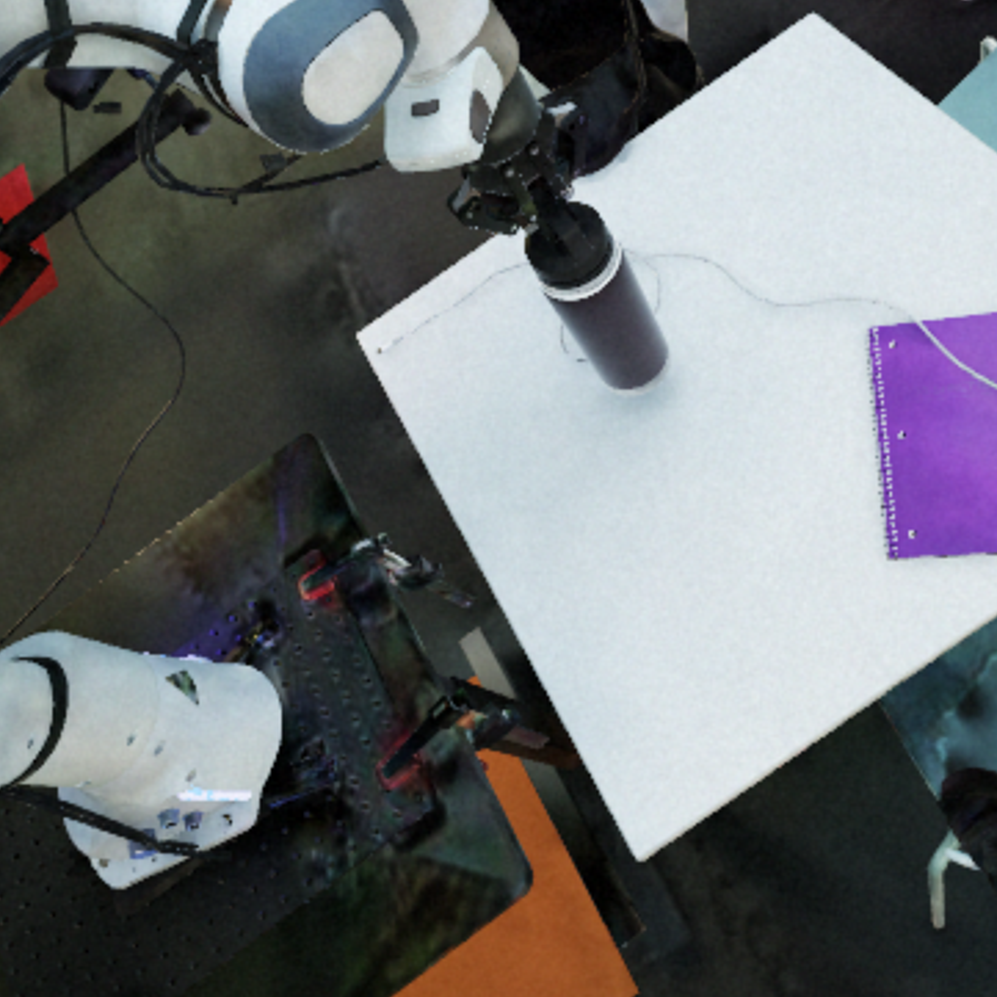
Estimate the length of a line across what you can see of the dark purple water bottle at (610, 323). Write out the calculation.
Physical size ≈ 8.2 cm
Edges: (577, 343), (648, 301)
Size in the image = √((648 - 577)² + (343 - 301)²) = 82 px
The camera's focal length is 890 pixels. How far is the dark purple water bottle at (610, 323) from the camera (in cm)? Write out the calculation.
Depth = focal length × physical size / size in the image = 890 × 8.2 / 82 = 89.0 cm
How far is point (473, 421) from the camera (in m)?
1.097
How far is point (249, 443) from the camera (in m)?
2.166
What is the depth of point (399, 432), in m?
2.047
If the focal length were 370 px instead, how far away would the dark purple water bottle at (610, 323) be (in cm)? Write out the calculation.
Depth = focal length × physical size / size in the image = 370 × 8.2 / 82 = 37.0 cm
